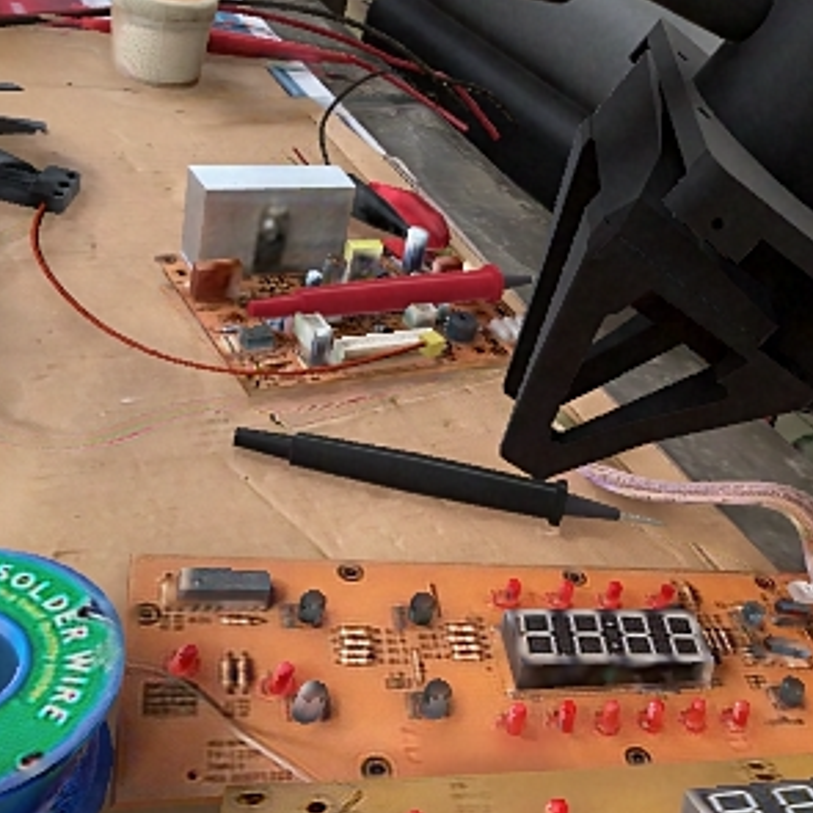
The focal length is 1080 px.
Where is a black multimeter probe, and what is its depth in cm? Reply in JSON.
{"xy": [461, 489], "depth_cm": 29.9}
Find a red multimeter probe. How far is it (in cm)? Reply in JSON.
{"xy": [469, 287], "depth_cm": 37.7}
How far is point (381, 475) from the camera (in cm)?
29.6
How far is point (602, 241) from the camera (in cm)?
22.6
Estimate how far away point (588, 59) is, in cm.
66.0
